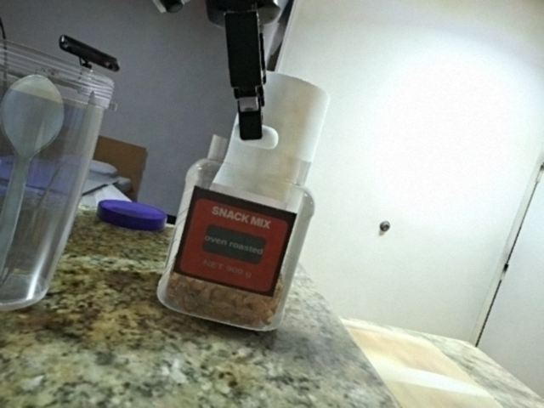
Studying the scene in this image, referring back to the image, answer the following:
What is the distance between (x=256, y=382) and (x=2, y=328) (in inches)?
7.15

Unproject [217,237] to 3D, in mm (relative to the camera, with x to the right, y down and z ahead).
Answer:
(-49, 30, 319)

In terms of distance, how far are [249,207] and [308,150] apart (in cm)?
24.4

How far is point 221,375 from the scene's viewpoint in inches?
10.30

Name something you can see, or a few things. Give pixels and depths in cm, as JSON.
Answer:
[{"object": "clear jar", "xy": [227, 189], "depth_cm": 31.3}]

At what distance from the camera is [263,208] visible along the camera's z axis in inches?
12.51

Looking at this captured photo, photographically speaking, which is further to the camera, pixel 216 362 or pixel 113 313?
pixel 113 313

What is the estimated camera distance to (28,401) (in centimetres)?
19.3

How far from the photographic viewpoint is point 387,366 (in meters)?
0.54

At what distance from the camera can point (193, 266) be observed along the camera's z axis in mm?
322

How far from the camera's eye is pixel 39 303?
0.940 feet

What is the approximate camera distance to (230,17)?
0.941 feet

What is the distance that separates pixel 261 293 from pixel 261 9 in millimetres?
267

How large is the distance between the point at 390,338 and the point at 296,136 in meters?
0.41

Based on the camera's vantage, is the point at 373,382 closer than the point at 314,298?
Yes

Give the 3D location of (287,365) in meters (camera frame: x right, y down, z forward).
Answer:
(0.013, 0.136, 0.300)

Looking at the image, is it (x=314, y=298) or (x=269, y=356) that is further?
(x=314, y=298)

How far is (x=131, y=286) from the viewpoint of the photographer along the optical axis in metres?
0.36
